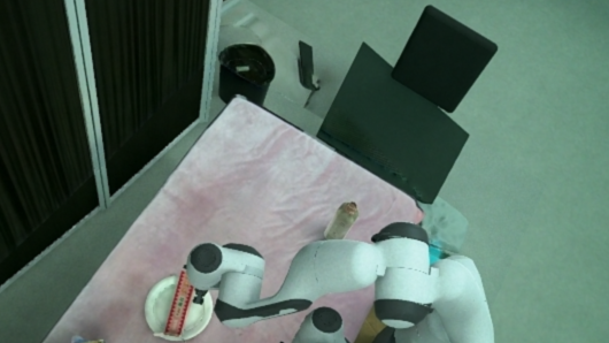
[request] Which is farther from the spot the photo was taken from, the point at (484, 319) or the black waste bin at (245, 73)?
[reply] the black waste bin at (245, 73)
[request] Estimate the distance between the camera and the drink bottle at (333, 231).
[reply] ~6.4 feet
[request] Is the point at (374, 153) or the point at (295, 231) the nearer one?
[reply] the point at (295, 231)
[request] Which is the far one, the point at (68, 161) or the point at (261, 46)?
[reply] the point at (261, 46)
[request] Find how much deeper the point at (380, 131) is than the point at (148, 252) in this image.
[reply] ~2.3 feet
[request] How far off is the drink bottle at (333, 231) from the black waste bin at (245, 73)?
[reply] ~3.9 feet
